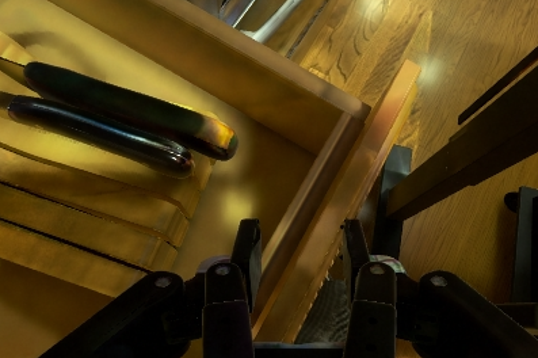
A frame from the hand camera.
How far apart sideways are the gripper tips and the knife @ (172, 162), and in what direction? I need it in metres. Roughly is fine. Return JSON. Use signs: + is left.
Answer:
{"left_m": 0.08}
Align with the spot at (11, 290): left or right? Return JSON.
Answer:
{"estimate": "left"}
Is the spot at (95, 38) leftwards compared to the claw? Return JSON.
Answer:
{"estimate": true}
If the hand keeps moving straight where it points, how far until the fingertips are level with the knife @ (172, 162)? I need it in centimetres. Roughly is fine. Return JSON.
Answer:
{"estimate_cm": 7}
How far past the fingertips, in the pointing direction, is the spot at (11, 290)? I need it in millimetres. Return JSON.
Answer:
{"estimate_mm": 68}
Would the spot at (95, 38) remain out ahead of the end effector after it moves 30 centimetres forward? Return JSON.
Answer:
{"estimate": false}
